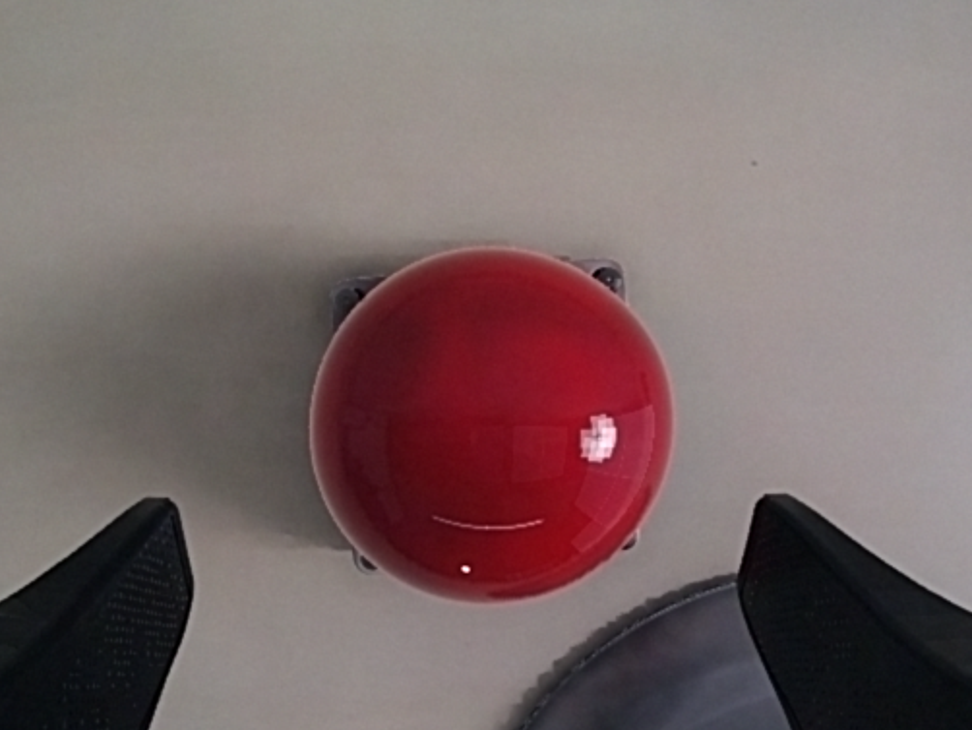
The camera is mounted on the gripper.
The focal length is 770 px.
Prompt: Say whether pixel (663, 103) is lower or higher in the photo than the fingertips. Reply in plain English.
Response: In the photo, pixel (663, 103) appears higher than the fingertips.

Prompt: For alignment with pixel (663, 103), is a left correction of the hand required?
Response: No

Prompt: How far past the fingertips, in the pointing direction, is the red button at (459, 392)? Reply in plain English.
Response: The red button at (459, 392): 3.7 centimetres.

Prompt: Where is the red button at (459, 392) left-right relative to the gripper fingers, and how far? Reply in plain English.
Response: 0.1 centimetres left or so.

